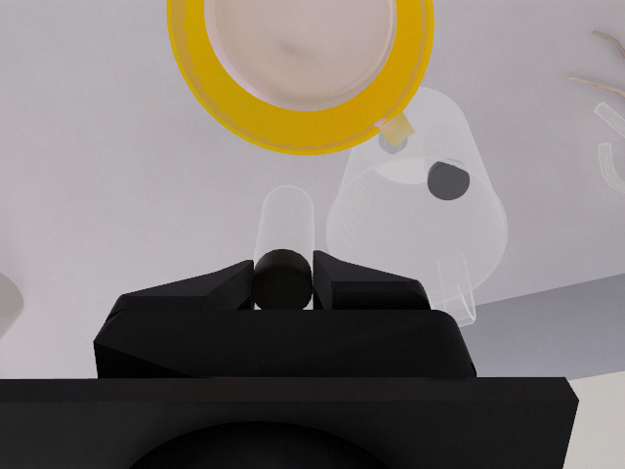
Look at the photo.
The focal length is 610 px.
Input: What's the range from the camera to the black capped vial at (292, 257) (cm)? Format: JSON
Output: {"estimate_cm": 19.0}
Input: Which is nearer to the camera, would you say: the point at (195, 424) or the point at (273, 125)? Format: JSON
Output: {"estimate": "point at (195, 424)"}
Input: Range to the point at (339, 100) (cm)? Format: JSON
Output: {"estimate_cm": 28.8}
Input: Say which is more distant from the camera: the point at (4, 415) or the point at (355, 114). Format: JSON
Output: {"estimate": "point at (355, 114)"}
